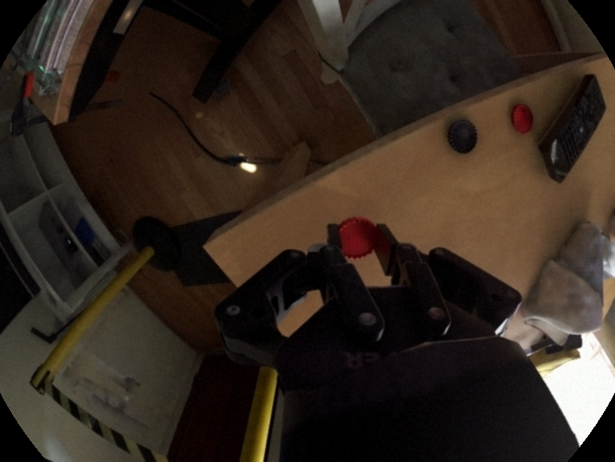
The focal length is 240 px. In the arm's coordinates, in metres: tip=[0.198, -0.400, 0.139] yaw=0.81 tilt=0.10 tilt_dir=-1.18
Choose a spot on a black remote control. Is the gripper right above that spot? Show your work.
Black remote control: at (556, 147)
Going straight down, the gripper lands at: (348, 204)
Gap right in the picture ≈ 0.226 m
Gap up in the picture ≈ 0.090 m
Picture right, in the arm's axes = (cos(yaw), sin(yaw)) = (cos(0.81), sin(0.81)) = (0.689, 0.724)
Picture up, in the arm's axes = (-sin(yaw), cos(yaw)) = (-0.724, 0.689)
Move = gap right × picture right + gap up × picture up = 0.226 × (0.689, 0.724) + 0.090 × (-0.724, 0.689) = (0.091, 0.226) m
New position = tip + move = (0.198, -0.400) + (0.091, 0.226) = (0.289, -0.174) m
Length of the move = √(0.091² + 0.226²) = 0.244 m
Lined up (within 0.02 m)? 0.244 ≥ 0.02, so no
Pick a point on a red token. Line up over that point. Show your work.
Red token: at (521, 119)
Going straight down, the gripper lands at: (348, 204)
Gap right in the picture ≈ 0.182 m
Gap up in the picture ≈ 0.107 m
Picture right, in the arm's axes = (cos(yaw), sin(yaw)) = (cos(0.81), sin(0.81)) = (0.689, 0.724)
Picture up, in the arm's axes = (-sin(yaw), cos(yaw)) = (-0.724, 0.689)
Move = gap right × picture right + gap up × picture up = 0.182 × (0.689, 0.724) + 0.107 × (-0.724, 0.689) = (0.048, 0.205) m
New position = tip + move = (0.198, -0.400) + (0.048, 0.205) = (0.246, -0.195) m
Length of the move = √(0.048² + 0.205²) = 0.211 m
Lined up before the move (within 0.02 m)? 0.211 ≥ 0.02, so no
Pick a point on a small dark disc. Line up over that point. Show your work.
Small dark disc: at (461, 134)
Going straight down, the gripper lands at: (348, 204)
Gap right in the picture ≈ 0.104 m
Gap up in the picture ≈ 0.077 m
Picture right, in the arm's axes = (cos(yaw), sin(yaw)) = (cos(0.81), sin(0.81)) = (0.689, 0.724)
Picture up, in the arm's axes = (-sin(yaw), cos(yaw)) = (-0.724, 0.689)
Move = gap right × picture right + gap up × picture up = 0.104 × (0.689, 0.724) + 0.077 × (-0.724, 0.689) = (0.016, 0.128) m
New position = tip + move = (0.198, -0.400) + (0.016, 0.128) = (0.214, -0.272) m
Length of the move = √(0.016² + 0.128²) = 0.129 m
Lined up before the move (within 0.02 m)? 0.129 ≥ 0.02, so no
